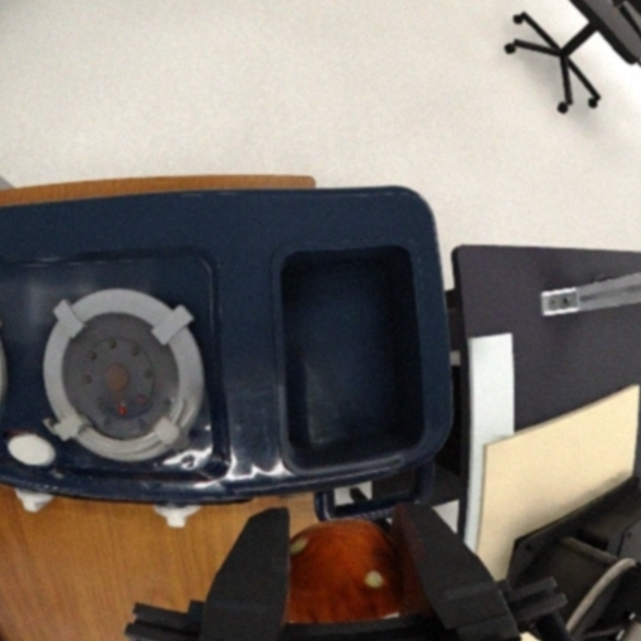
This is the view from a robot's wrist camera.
- What forward distance along the gripper's axis separates the fingertips from the dark blue toy stove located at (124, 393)? Reply in plain English.
- The dark blue toy stove: 60 mm.
- Should the TCP slide left or right to align with the dark blue toy stove? Reply in plain English.
- Left, that's it.
- For the tool to point directly at the dark blue toy stove, does it move up or down in the camera picture? Reply in plain English.
- That's a move up.
